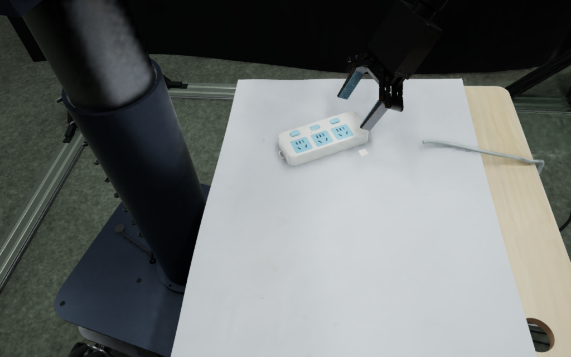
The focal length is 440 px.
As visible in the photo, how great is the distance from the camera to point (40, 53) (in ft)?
7.22

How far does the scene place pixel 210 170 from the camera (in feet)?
5.53

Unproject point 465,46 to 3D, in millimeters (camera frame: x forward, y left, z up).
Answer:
(1844, -764, 561)

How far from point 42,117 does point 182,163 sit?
4.873 ft

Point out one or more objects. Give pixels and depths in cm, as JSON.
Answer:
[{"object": "white power strip", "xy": [344, 131], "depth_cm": 82.9}, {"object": "grey cord", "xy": [460, 145], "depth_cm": 81.4}]

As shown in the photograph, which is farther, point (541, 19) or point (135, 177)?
point (541, 19)

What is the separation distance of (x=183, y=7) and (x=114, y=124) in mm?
1511

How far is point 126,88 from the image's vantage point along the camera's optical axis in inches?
25.04

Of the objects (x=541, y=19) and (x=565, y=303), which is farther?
(x=541, y=19)

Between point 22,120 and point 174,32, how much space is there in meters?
0.80

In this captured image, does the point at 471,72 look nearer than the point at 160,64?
Yes

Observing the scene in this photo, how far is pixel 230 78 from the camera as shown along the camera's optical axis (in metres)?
2.05

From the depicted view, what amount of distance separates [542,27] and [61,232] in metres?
2.03

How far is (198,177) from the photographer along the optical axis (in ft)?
5.47

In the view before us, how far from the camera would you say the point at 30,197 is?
1633 mm

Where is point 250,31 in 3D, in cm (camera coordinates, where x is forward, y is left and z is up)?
(197.0, 15.8, 66.5)

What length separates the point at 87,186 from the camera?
1676mm

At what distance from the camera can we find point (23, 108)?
6.582 ft
